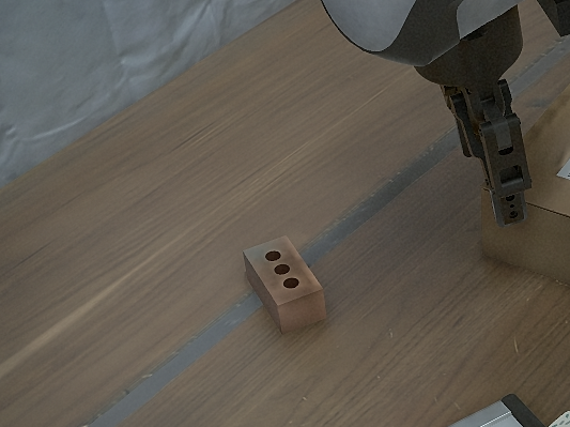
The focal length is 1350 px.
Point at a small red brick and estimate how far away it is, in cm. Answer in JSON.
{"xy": [296, 306], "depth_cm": 95.5}
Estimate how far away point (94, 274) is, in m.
1.033
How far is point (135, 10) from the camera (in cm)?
117.0
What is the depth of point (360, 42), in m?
0.715
